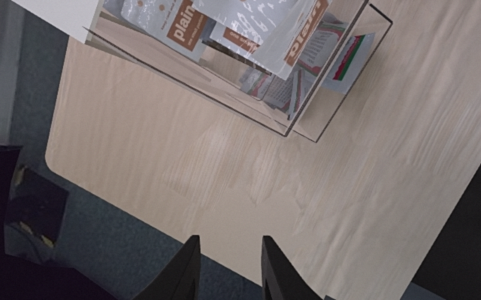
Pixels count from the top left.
planar end effector move to the spot at pixel column 262, row 28:
20 mm right, then 73 mm up.
fingertip line-up move for the spot at pixel column 352, row 58:
122 mm right, then 43 mm up.
camera range to the spot at pixel column 352, row 58:
284 mm.
vertical error from the gripper axis to the spot at pixel column 291, row 64, wrist view:
50 mm up.
